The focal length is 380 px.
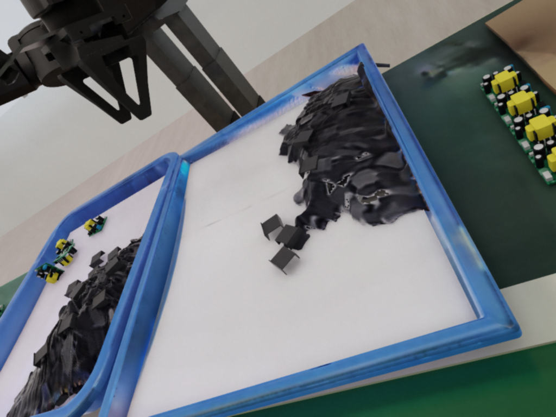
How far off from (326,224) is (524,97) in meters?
0.20

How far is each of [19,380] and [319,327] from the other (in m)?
0.47

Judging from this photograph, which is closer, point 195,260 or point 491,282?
point 491,282

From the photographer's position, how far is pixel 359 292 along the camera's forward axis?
0.30m

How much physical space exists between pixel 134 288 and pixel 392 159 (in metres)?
0.33

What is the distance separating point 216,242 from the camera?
46.2 centimetres

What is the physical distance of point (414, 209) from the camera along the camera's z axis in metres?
0.32

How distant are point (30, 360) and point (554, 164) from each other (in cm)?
66.7

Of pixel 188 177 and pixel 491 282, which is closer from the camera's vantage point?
pixel 491 282

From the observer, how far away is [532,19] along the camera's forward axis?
1.285ft

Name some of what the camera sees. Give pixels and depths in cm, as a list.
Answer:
- blue tray (434,346): 21.8 cm

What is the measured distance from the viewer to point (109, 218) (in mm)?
696

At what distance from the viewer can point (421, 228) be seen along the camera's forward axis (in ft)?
1.00

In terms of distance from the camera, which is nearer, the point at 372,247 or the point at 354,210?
the point at 372,247

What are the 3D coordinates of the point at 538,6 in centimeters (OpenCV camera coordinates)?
(27.3, -21.1, 39.9)

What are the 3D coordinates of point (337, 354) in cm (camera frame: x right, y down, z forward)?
(4.3, 10.6, 27.5)

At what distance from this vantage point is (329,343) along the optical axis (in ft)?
0.94

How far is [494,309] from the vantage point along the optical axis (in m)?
0.21
